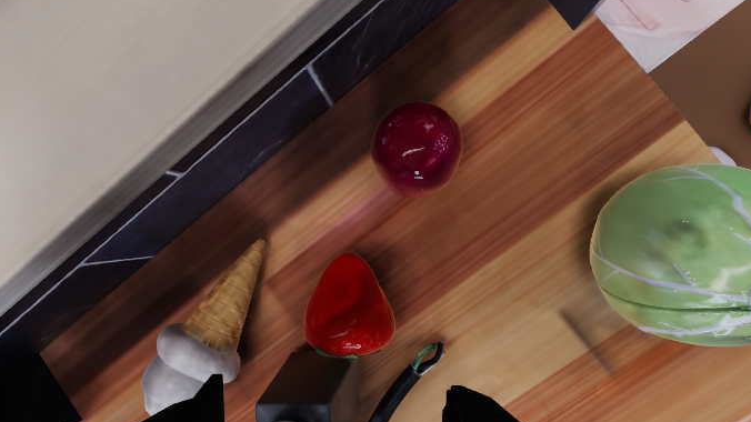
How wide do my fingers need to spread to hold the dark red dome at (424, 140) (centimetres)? 3.7 cm
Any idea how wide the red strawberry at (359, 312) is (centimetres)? 3.8 cm
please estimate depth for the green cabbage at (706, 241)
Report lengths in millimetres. 114 mm
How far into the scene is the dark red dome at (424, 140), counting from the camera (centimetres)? 14.4 cm
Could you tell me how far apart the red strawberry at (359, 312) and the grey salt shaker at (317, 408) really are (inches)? 1.5 in
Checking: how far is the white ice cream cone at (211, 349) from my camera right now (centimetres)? 16.7 cm
